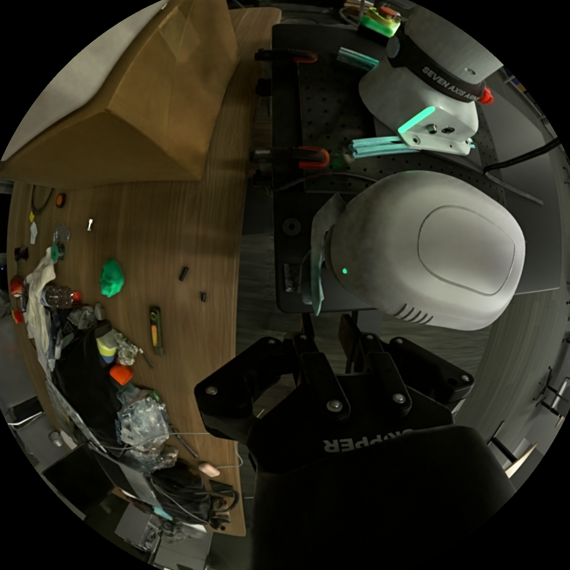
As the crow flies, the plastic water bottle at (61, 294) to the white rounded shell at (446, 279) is sixty-nine centimetres.
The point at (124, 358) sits thirty-eight centimetres from the camera.
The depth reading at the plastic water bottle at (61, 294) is thirty-three centimetres.
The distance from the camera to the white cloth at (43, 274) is thirty-one centimetres.
